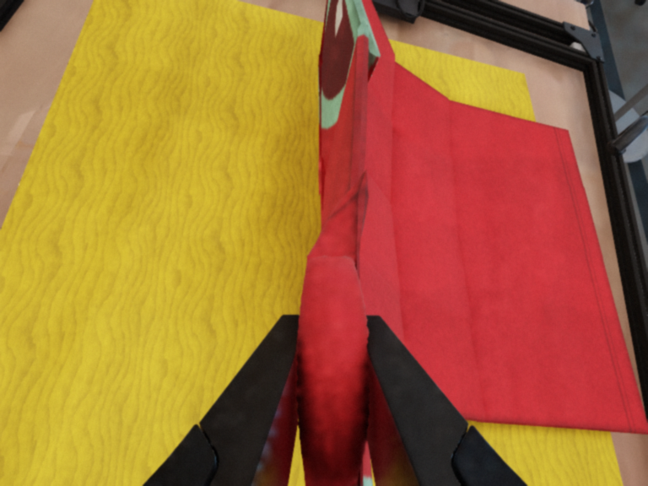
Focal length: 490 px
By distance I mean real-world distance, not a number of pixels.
Operator: I want to know how far pixel (483, 369) is from pixel (255, 263). Tell me briefly.
Robot: The estimated distance from pixel (255, 263) to pixel (483, 369) is 7.4 inches.
Operator: I want to know how far pixel (377, 72) is from pixel (13, 439). Tell me briefly.
Robot: The estimated distance from pixel (13, 439) to pixel (377, 72) is 14.1 inches.
Operator: I want to know how far pixel (612, 211) is from pixel (7, 256). Tell me briefly.
Robot: The estimated distance from pixel (7, 256) to pixel (612, 211) is 25.1 inches.
